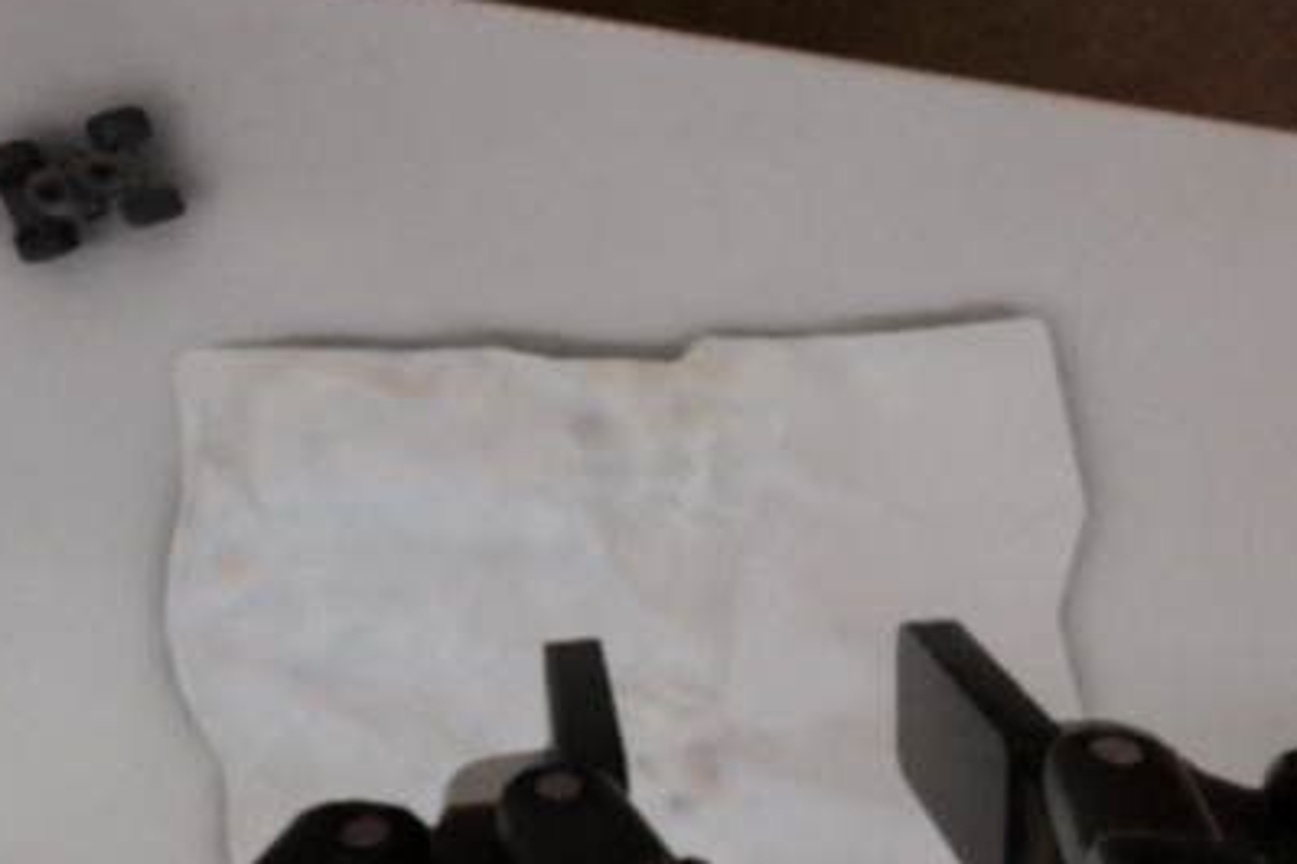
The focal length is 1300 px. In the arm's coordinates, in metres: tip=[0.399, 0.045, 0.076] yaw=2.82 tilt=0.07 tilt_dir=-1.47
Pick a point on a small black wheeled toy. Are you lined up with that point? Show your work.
Small black wheeled toy: pixel (37, 239)
Where the gripper would land: (655, 496)
Gap right in the picture ≈ -0.130 m
Gap up in the picture ≈ 0.064 m
Picture right, in the arm's axes = (cos(yaw), sin(yaw)) = (cos(2.82), sin(2.82)) = (-0.949, 0.316)
Picture up, in the arm's axes = (-sin(yaw), cos(yaw)) = (-0.316, -0.949)
Move = gap right · picture right + gap up · picture up = -0.130 · (-0.949, 0.316) + 0.064 · (-0.316, -0.949) = (0.103, -0.102) m
New position = tip + move = (0.399, 0.045) + (0.103, -0.102) = (0.502, -0.057) m
Length of the move = √(0.103² + (-0.102)²) = 0.145 m
Lined up (within 0.02 m)? 0.145 ≥ 0.02, so no
